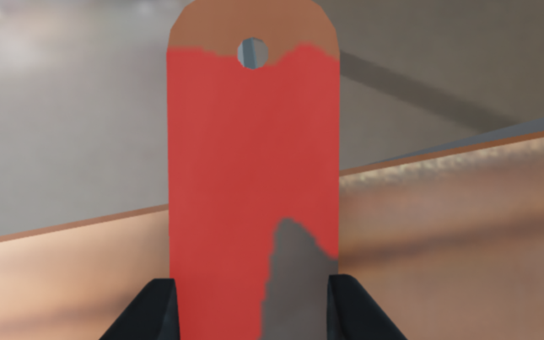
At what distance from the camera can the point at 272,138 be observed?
4.49 inches

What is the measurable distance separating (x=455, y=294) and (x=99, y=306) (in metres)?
0.063

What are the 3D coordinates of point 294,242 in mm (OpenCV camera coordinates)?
(3, 9, 116)

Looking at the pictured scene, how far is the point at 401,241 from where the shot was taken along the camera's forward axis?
0.164m

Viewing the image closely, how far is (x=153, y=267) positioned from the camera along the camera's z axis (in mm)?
164

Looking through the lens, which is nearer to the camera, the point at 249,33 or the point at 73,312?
the point at 249,33

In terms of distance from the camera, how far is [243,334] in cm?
11.8

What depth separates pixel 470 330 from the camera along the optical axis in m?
0.167

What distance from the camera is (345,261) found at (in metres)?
0.164

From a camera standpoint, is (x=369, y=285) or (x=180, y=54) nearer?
(x=180, y=54)

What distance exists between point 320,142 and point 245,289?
0.069 feet

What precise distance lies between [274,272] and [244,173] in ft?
0.043

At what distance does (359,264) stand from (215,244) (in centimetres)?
5.4

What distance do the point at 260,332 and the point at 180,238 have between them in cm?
1.6

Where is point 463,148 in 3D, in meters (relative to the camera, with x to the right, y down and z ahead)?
(0.034, -0.004, 0.166)

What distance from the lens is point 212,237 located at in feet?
0.381

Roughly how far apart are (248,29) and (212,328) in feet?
0.125

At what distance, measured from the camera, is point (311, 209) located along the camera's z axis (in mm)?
115

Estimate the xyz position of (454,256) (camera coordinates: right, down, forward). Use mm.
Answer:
(32, 15, 165)

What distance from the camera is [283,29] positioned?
11.2cm
